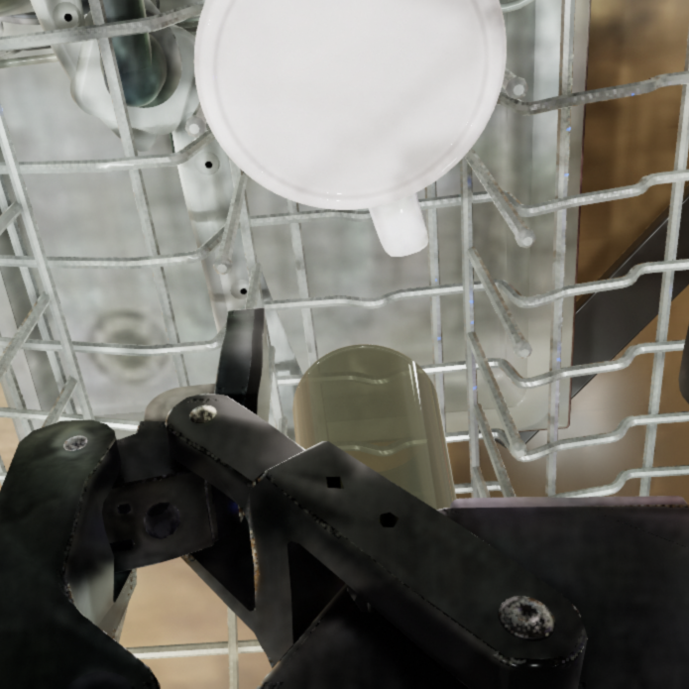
In this image, the depth of point column 274, row 87 is roughly 20.6 cm.
In this image, the depth of point column 639, row 92 is roughly 28.9 cm.
In this image, the depth of the white mug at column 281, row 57 is roughly 20.1 cm.
In this image, the depth of the dishwasher rack at column 127, row 37 is roughly 28.6 cm.
In this image, the depth of point column 483, row 68 is roughly 20.2 cm.
In its own frame, the gripper should go toward the white mug by 4.2 cm to the left and 4.8 cm up.
The horizontal and vertical correction to target the dishwasher rack at column 127, row 37 is 10.2 cm to the left and 4.4 cm up.
